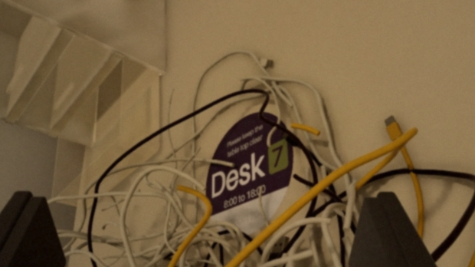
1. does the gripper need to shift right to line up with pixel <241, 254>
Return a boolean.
True
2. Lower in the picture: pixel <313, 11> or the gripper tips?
The gripper tips
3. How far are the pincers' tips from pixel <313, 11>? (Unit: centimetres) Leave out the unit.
35.2
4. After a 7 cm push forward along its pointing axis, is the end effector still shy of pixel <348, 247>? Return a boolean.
True
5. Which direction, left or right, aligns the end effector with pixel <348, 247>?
right
